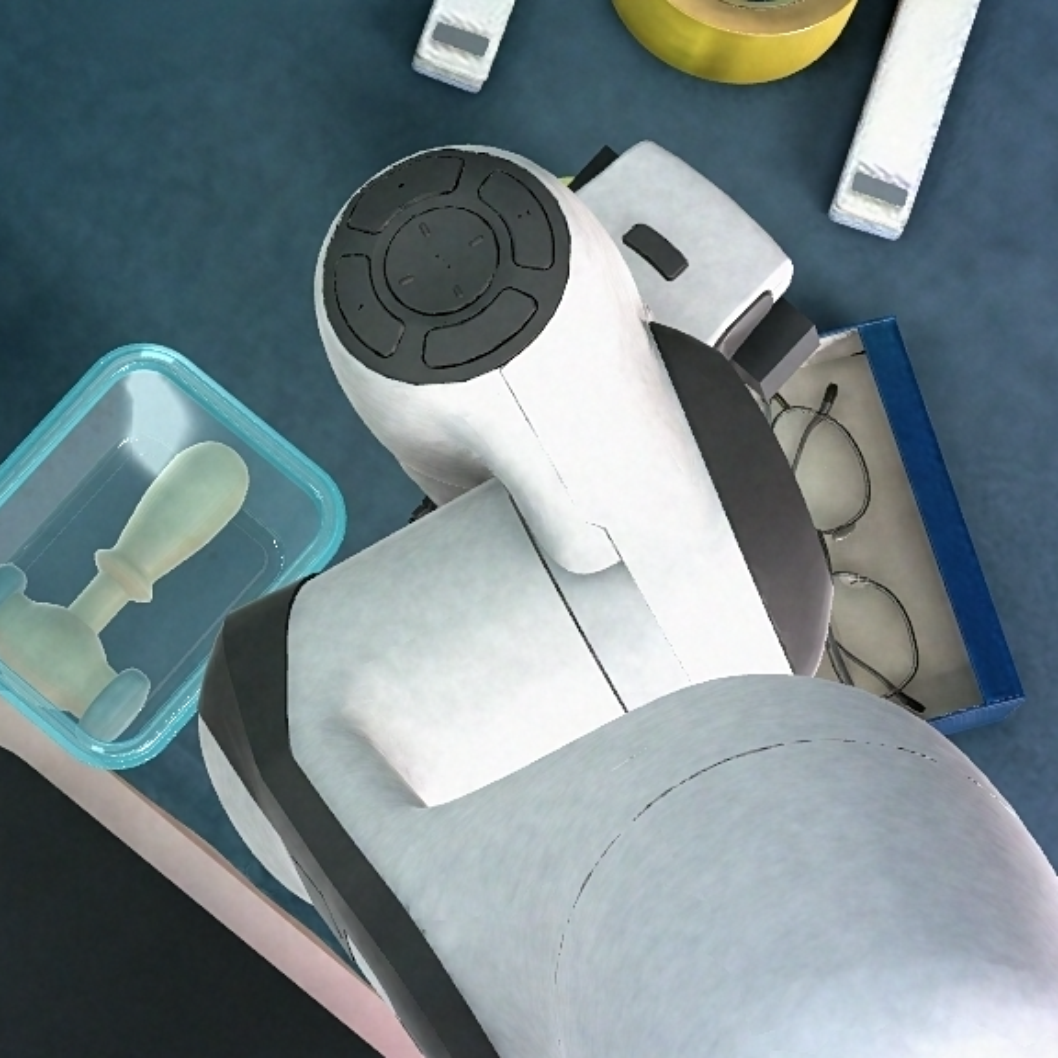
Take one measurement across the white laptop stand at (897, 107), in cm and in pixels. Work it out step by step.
Physical span ≈ 3.1 cm
Opposite edges: (867, 97), (940, 122)
Apparent span = √((940 - 867)² + (122 - 97)²) = 77 px
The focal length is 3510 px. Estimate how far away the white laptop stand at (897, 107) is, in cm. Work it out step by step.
Distance from the camera = focal length · physical span / apparent span = 3510 · 3.1 / 77 = 141.3 cm
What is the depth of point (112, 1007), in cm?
189.0
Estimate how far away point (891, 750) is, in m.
0.720
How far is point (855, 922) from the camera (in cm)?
65.2
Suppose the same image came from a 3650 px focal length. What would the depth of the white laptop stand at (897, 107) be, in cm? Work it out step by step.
Distance from the camera = focal length · physical span / apparent span = 3650 · 3.1 / 77 = 146.9 cm
